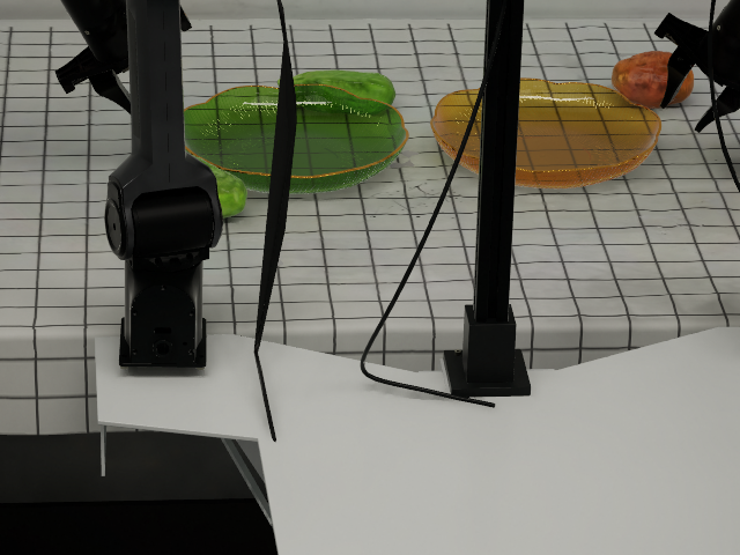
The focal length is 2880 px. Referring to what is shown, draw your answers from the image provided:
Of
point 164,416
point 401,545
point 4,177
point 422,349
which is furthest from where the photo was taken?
point 4,177

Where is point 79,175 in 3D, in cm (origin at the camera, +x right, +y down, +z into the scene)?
(-30.6, -10.8, 302.9)

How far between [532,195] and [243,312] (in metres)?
0.40

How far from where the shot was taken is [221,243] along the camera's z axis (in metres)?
2.89

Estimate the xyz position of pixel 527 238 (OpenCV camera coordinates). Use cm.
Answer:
(16.0, -3.9, 291.6)

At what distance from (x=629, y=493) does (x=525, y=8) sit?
44.03 inches

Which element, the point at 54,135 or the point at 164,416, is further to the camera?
the point at 54,135

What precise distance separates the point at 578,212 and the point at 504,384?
0.40 m

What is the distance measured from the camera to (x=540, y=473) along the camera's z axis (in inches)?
98.47

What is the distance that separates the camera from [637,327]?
2.76 meters

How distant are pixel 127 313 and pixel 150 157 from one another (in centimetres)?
15.8

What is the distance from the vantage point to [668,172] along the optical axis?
3071 millimetres

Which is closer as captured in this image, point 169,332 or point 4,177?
point 169,332

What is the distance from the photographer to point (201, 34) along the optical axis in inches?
133.53

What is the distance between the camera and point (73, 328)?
2.72m

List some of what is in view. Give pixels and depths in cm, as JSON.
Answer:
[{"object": "black wire", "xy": [376, 378], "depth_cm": 262.2}]

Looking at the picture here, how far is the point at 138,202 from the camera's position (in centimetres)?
259.4

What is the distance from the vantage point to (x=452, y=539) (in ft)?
7.88
